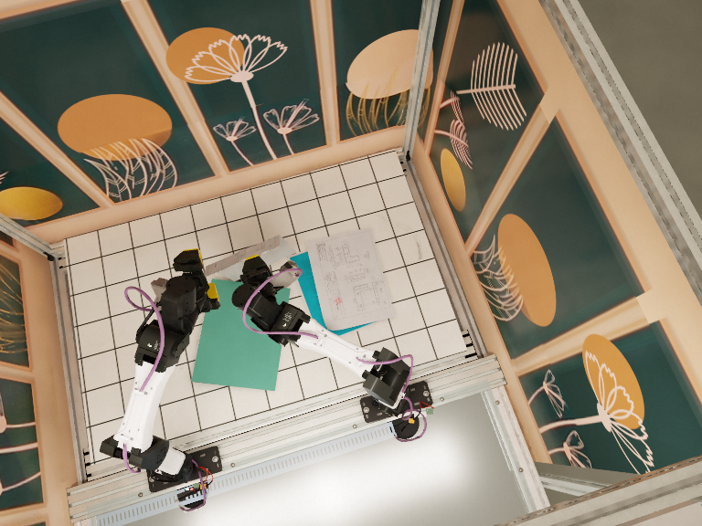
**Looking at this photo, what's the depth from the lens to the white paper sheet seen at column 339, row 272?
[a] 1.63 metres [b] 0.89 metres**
a

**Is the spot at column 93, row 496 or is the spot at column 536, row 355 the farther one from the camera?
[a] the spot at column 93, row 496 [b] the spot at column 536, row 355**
a

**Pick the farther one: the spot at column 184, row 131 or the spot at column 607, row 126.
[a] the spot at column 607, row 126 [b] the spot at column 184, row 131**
b

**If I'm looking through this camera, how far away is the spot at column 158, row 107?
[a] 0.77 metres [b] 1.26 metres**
b

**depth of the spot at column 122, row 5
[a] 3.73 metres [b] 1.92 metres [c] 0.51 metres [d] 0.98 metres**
d

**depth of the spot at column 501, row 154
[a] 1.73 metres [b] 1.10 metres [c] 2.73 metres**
b

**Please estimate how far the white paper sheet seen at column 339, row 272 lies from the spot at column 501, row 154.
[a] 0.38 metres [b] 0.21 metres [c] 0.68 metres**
c

